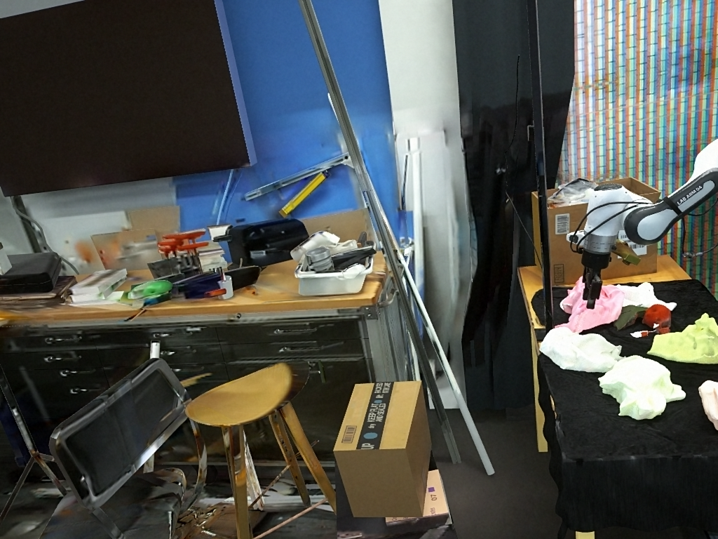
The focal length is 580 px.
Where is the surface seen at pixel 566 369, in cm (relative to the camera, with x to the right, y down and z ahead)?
(59.9, 28.9, 168.1)

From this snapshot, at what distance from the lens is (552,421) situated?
60.63 inches

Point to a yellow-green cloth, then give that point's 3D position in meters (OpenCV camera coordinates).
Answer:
[705, 344], at (0.959, 0.207, 1.608)

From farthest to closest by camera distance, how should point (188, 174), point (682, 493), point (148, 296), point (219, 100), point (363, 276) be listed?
1. point (188, 174)
2. point (219, 100)
3. point (148, 296)
4. point (363, 276)
5. point (682, 493)

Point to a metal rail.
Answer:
(397,278)

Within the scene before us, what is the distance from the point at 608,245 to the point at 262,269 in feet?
5.145

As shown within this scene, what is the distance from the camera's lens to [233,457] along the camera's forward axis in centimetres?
193.4

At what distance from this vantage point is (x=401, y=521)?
5.512 ft

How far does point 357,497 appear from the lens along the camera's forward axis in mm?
1675

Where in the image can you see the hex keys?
(180, 239)

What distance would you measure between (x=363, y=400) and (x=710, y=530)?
0.955 m

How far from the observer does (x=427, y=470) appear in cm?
182.5

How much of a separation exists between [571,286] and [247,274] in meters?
1.293

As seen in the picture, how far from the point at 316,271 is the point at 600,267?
1.038 m

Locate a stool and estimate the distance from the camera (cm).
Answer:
(225, 413), 194.1 cm

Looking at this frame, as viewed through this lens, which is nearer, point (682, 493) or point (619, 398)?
point (682, 493)

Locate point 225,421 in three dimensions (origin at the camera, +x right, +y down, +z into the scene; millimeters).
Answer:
(-436, 495, 1896)

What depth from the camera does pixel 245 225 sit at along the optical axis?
8.578 ft

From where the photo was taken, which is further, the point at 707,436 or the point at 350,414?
the point at 350,414

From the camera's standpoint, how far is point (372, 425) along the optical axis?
1.701 metres

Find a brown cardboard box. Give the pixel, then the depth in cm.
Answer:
(391,436), 164.4 cm

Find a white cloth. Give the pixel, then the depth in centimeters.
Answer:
(559,348), 170.1 centimeters

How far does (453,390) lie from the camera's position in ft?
8.483
